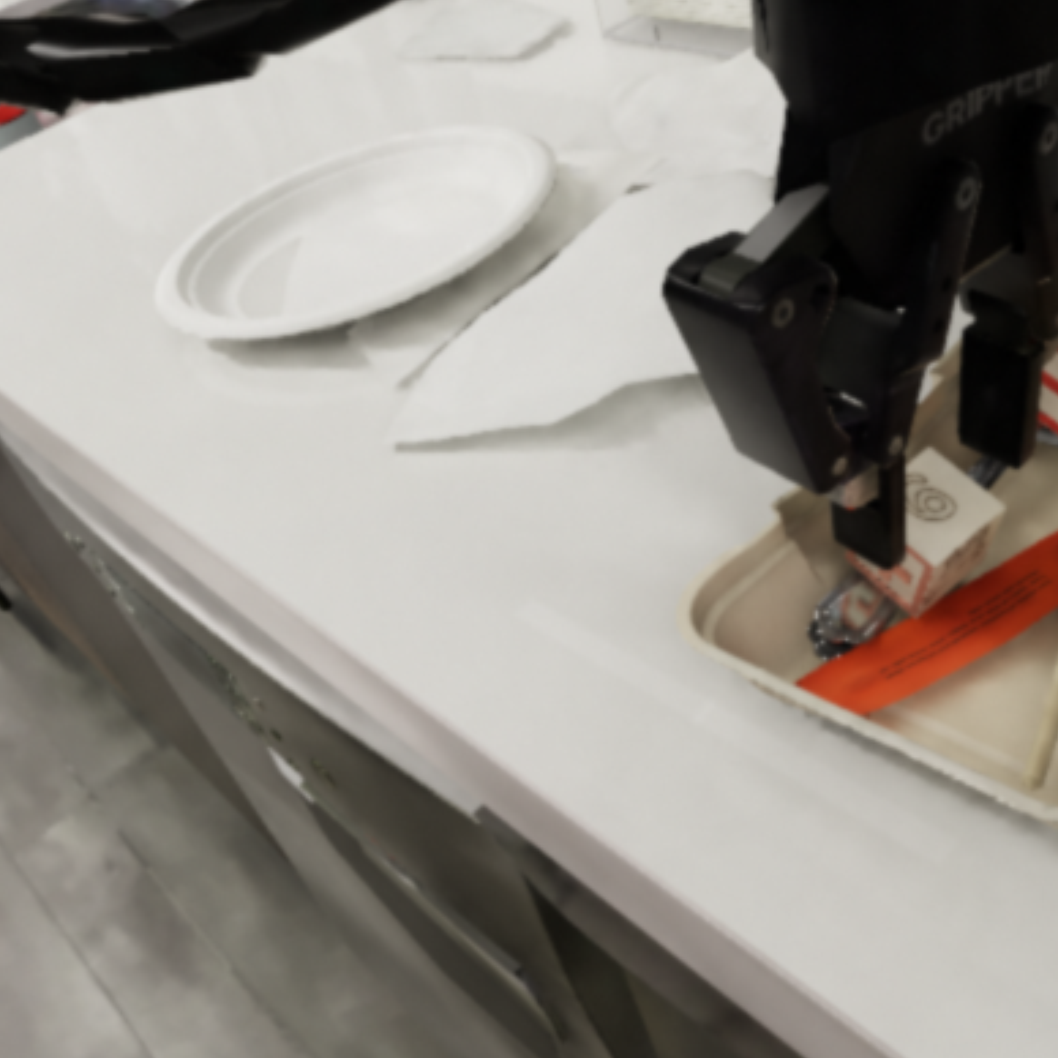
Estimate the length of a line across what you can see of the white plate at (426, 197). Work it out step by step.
Physical size ≈ 22.2 cm
Edge pixels: (160, 313), (555, 155)
Size in pixels = √((555 − 160)² + (313 − 155)²) = 425 px
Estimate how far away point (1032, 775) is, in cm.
26.0
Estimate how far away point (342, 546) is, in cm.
45.2
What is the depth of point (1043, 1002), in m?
0.27
